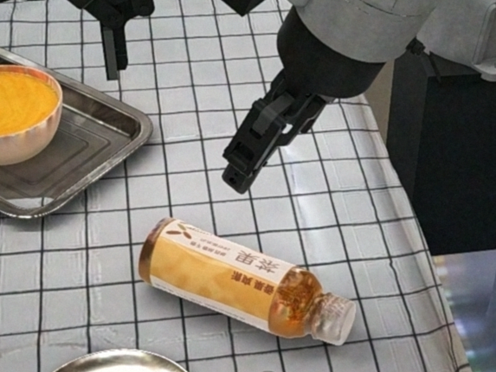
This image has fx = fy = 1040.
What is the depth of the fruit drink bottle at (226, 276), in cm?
86.5
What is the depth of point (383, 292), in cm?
92.0
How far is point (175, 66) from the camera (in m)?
1.145
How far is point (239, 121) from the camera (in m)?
1.080
